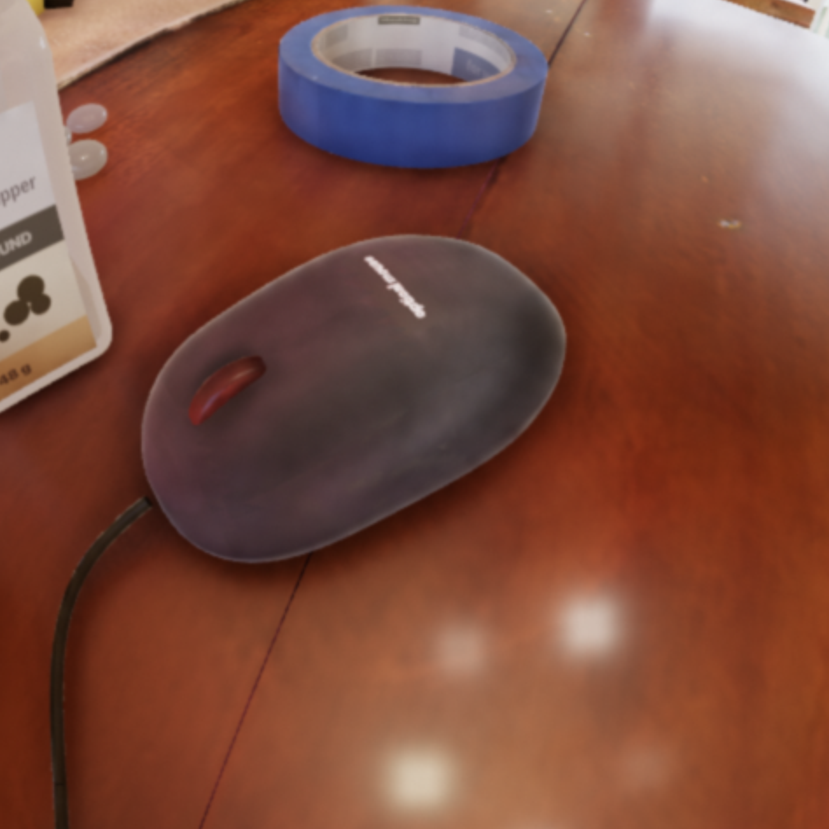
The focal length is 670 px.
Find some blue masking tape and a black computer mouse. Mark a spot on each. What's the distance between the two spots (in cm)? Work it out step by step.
Blue masking tape: at (506, 72), depth: about 23.5 cm
Black computer mouse: at (240, 404), depth: about 11.8 cm
Offset in the image plane: about 12.7 cm
Depth offset = 23.5 - 11.8 = 11.7 cm
Total distance = sqrt(offset in the image plane^2 + depth offset^2) = sqrt(12.7^2 + 11.7^2) = 17.3 cm
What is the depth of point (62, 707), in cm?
9.2
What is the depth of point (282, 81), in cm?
22.4
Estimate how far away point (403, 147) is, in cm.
21.9
